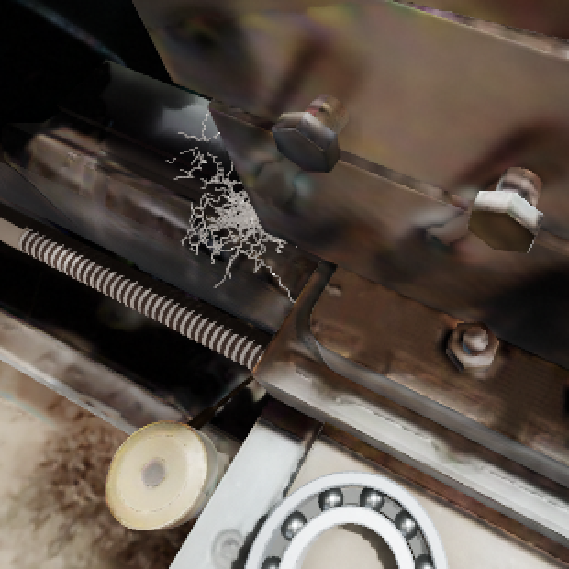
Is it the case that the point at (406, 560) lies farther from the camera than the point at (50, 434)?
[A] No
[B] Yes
[A] No
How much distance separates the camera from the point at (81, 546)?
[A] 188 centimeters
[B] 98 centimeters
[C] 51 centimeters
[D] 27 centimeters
[B] 98 centimeters
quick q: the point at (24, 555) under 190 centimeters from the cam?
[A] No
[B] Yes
[B] Yes
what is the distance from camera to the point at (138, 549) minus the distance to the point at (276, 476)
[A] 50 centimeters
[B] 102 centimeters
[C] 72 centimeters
[C] 72 centimeters
